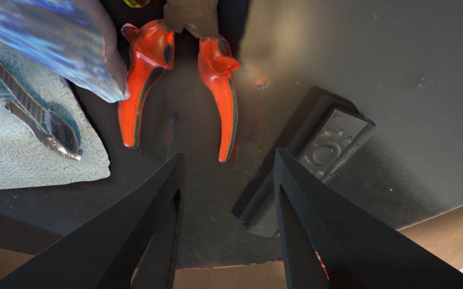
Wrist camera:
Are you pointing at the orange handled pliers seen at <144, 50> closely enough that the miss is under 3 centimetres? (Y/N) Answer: N.
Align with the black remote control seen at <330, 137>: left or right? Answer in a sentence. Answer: Aligning the TCP with the black remote control seen at <330, 137> requires a shift to the right.
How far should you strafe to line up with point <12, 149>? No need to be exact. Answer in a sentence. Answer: Lining my fingers up with point <12, 149> takes a sideways move of 17 centimetres left.
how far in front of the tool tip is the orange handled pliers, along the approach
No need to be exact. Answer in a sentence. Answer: Only counting the approach direction, the orange handled pliers are forward of the fingertip plane by 8 centimetres.
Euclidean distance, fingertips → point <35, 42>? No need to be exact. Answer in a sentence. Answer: The gap from the gripper tips to point <35, 42> is around 12 centimetres.
